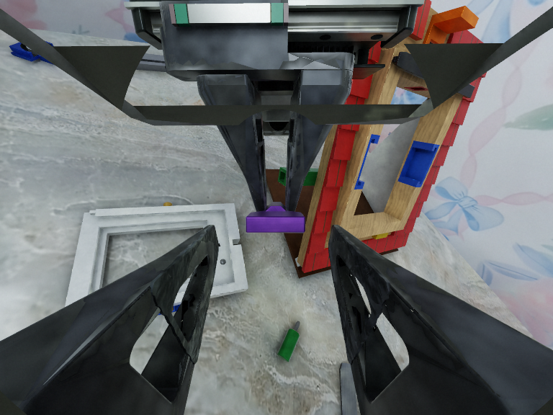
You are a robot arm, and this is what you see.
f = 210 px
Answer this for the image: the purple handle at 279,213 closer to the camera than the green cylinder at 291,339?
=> Yes
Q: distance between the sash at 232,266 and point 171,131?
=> They're about 25.0 centimetres apart.
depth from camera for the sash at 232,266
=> Looks like 23.6 centimetres.
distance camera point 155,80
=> It's 38.6 centimetres away.
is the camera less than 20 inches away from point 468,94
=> Yes
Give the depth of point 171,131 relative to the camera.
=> It's about 34.0 centimetres away.
